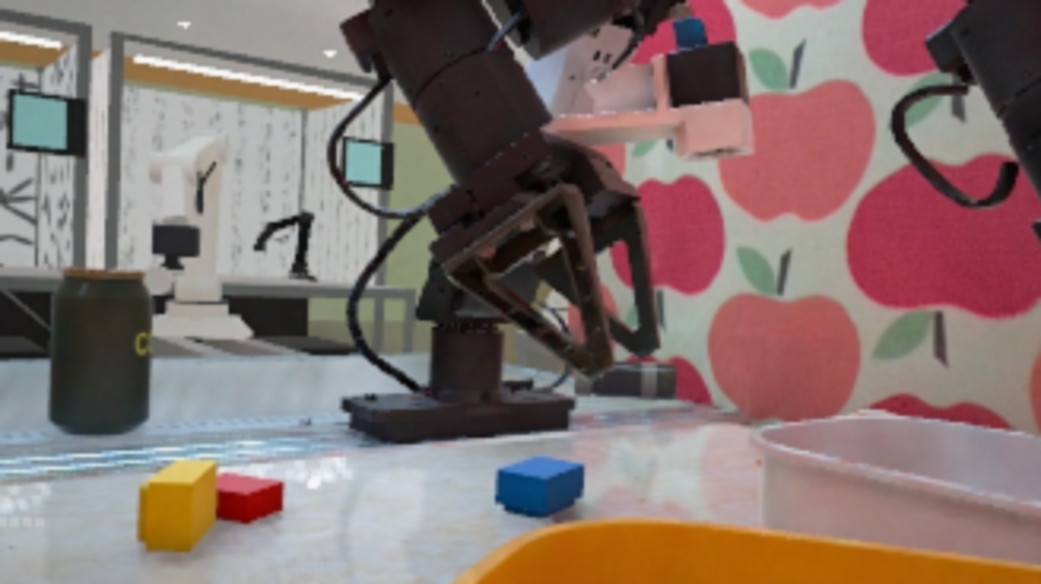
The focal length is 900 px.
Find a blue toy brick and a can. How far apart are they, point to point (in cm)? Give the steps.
Blue toy brick: at (547, 484), depth ≈ 49.4 cm
Can: at (80, 401), depth ≈ 62.0 cm
Offset across the image ≈ 32.2 cm
Depth offset = 62.0 − 49.4 = 12.6 cm
Total distance = √(offset across the image² + depth offset²) = √(32.2² + 12.6²) = 34.6 cm
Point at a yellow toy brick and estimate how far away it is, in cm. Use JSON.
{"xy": [176, 493], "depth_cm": 41.0}
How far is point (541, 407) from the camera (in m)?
0.774
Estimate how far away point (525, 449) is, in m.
0.689
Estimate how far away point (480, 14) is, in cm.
42.9
